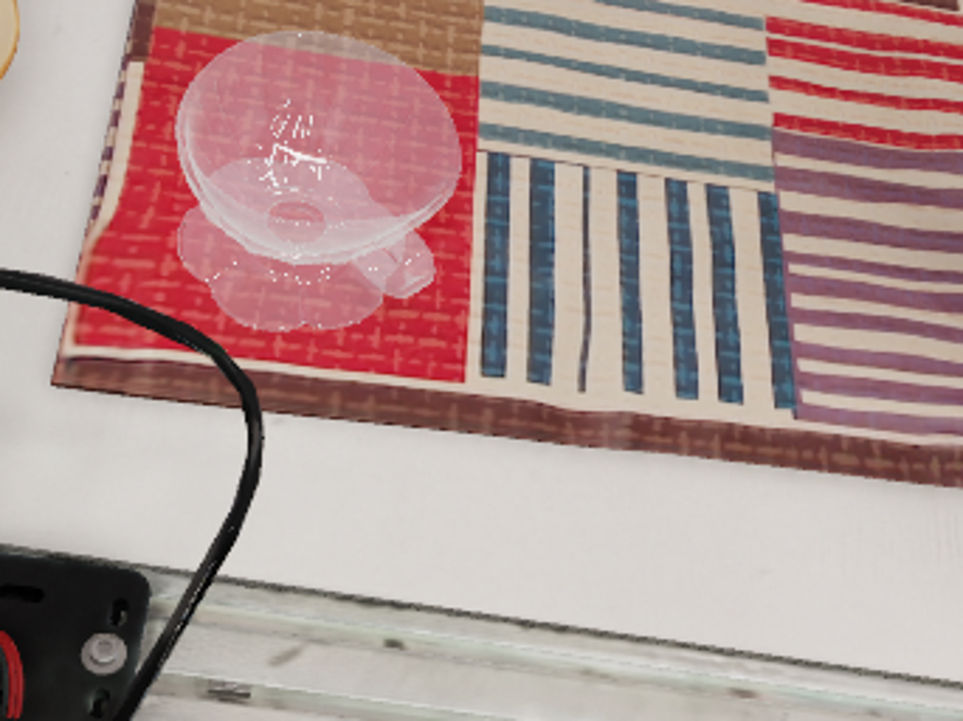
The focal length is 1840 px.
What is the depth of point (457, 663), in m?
0.71
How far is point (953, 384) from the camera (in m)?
0.86
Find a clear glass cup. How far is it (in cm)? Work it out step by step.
Position in the image: (313, 147)
Endpoints: (315, 31), (322, 329)
Apparent size = √((322 - 315)² + (329 - 31)²) = 298 px
Real size ≈ 12.7 cm
Depth = focal length × real size / apparent size = 1840 × 12.7 / 298 = 78.4 cm
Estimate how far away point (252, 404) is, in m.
0.57
